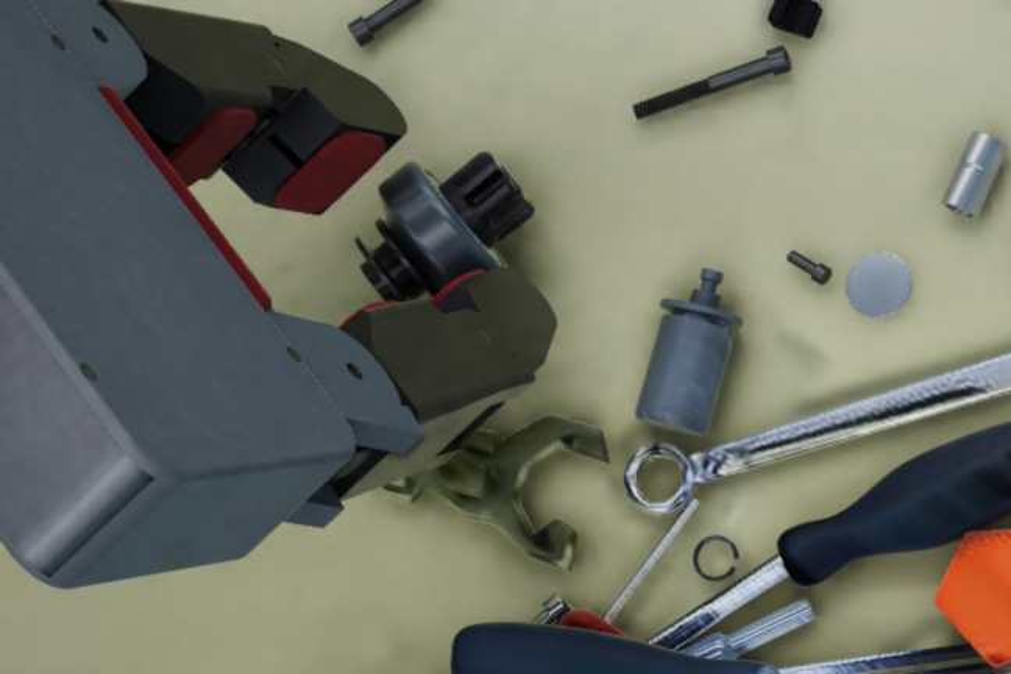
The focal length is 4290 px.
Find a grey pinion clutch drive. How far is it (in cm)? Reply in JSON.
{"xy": [418, 264], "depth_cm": 131.3}
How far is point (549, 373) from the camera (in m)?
1.34
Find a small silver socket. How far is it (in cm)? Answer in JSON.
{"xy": [989, 153], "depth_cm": 130.1}
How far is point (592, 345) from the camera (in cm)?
133.4
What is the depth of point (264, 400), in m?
1.10
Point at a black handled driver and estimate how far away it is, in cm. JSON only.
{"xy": [989, 479], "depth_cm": 126.2}
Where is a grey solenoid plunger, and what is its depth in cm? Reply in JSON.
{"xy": [693, 329], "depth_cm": 130.0}
